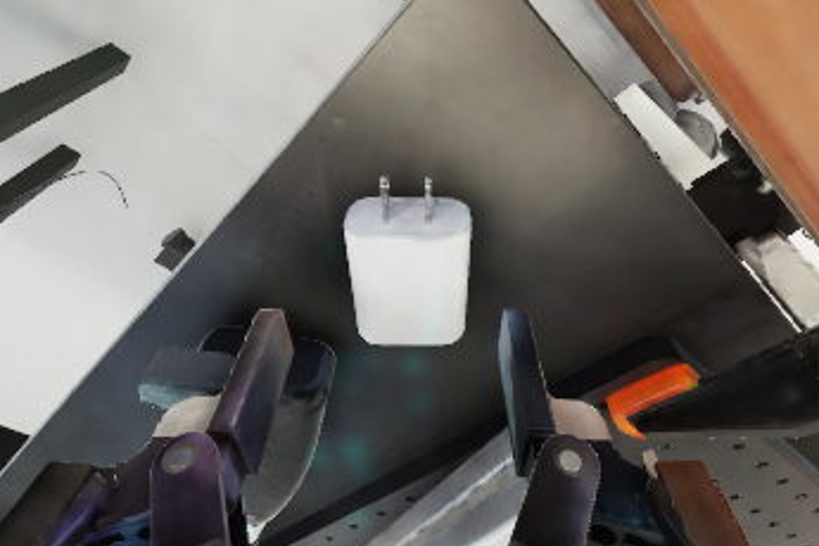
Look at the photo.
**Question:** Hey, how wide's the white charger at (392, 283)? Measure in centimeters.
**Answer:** 3.6 cm.

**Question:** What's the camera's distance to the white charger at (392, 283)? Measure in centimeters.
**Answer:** 14.3 cm.

